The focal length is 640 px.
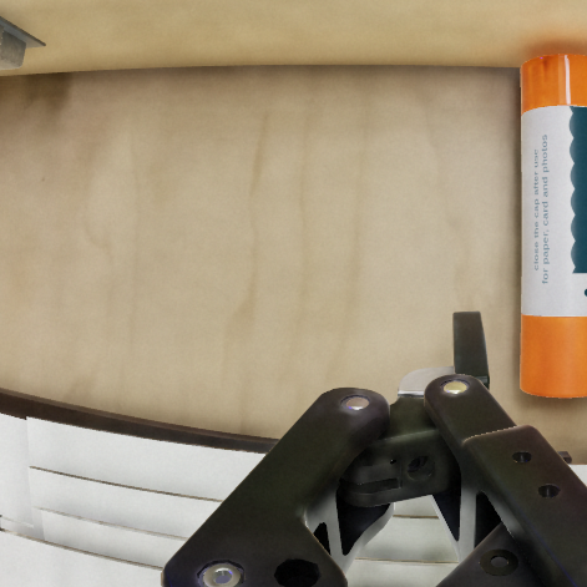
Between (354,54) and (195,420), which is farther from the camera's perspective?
(195,420)

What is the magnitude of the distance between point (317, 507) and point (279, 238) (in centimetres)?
13.0

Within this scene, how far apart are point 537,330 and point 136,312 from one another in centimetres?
13.7

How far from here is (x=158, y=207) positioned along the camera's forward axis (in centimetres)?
22.5

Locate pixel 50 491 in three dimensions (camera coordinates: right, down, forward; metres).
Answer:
(-0.092, 0.075, 0.222)

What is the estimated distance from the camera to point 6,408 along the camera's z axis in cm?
23.4

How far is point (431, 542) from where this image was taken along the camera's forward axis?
7.54 inches

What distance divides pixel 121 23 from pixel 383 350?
0.435 feet

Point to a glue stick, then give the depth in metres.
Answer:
[576, 224], 0.167 metres

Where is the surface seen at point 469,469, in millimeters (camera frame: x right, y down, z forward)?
(27, 28, 96)

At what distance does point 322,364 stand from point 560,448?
3.32 inches

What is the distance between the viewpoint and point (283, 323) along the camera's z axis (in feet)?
0.71

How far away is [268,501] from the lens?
9.2 centimetres

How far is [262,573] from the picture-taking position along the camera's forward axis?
0.08m

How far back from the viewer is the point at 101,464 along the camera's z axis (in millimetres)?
219

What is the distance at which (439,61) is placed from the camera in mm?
196
